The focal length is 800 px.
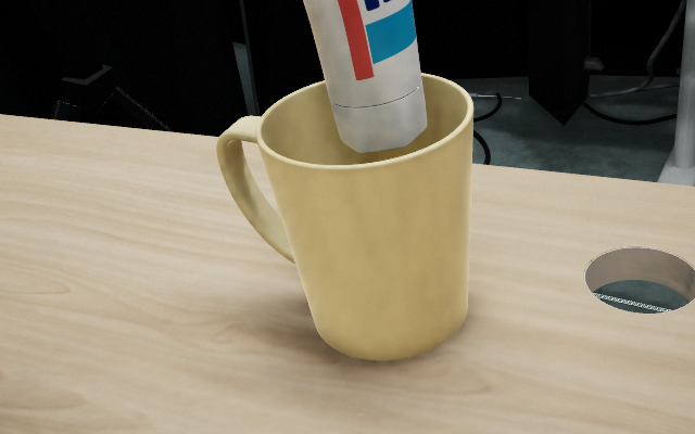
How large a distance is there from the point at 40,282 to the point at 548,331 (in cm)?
26.7

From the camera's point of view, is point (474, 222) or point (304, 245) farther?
point (474, 222)

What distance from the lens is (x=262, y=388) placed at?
33.8 centimetres

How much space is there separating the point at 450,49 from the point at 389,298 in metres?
1.791

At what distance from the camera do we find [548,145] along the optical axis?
1.767m

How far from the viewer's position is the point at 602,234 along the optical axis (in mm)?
399

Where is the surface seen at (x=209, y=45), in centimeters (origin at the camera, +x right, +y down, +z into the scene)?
(-28.5, -35.4, 164.4)

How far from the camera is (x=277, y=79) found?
166.7 cm

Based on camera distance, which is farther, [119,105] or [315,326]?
[119,105]

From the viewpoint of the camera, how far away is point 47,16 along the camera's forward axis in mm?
1426

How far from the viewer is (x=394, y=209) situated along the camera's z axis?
295mm

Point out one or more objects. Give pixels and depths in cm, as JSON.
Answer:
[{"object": "white toothpaste tube", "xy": [365, 72], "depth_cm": 29.3}, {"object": "yellow cup", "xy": [338, 219], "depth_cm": 29.9}]

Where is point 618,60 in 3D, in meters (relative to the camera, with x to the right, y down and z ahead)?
(0.665, -0.385, 1.964)

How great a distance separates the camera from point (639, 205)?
41.6cm

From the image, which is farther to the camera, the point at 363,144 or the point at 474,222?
the point at 474,222

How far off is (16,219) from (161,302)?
0.498 feet

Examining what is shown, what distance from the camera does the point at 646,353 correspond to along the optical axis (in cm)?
32.5

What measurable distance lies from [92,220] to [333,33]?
0.833 ft
